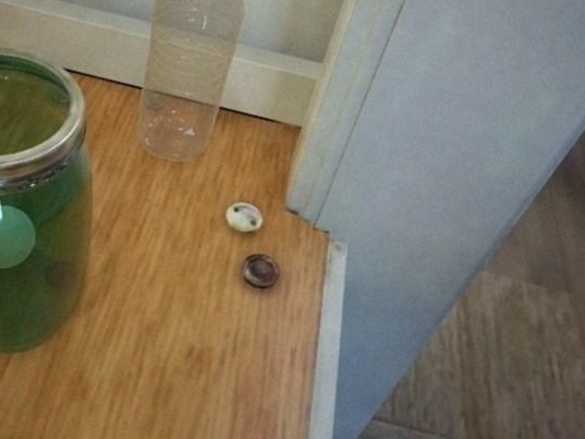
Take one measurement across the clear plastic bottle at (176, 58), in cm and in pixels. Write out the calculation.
Actual size: about 5.7 cm
Opposite edges: (148, 53), (228, 69)
Size in pixels = sqrt((228 - 148)^2 + (69 - 53)^2) = 82 px
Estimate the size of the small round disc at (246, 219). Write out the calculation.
Actual size: about 2.8 cm
Opposite edges: (227, 210), (260, 226)
Size in pixels = sqrt((260 - 227)^2 + (226 - 210)^2) = 37 px
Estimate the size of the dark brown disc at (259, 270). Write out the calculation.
Actual size: about 2.8 cm
Opposite edges: (247, 258), (274, 285)
Size in pixels = sqrt((274 - 247)^2 + (285 - 258)^2) = 38 px
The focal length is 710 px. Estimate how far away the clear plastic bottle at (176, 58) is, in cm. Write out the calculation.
Depth = focal length * actual size / size in pixels = 710 * 5.7 / 82 = 49.4 cm
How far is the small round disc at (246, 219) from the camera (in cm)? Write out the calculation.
Depth = focal length * actual size / size in pixels = 710 * 2.8 / 37 = 53.7 cm
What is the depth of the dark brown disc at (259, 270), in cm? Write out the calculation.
Depth = focal length * actual size / size in pixels = 710 * 2.8 / 38 = 52.3 cm
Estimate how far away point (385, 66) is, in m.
0.43
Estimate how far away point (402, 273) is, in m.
0.57
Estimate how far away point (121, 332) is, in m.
0.45
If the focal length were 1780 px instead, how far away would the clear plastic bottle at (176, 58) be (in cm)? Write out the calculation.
Depth = focal length * actual size / size in pixels = 1780 * 5.7 / 82 = 123.7 cm
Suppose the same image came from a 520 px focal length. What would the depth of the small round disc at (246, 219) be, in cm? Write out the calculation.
Depth = focal length * actual size / size in pixels = 520 * 2.8 / 37 = 39.4 cm
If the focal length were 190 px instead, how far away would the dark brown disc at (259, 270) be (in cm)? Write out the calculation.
Depth = focal length * actual size / size in pixels = 190 * 2.8 / 38 = 14.0 cm
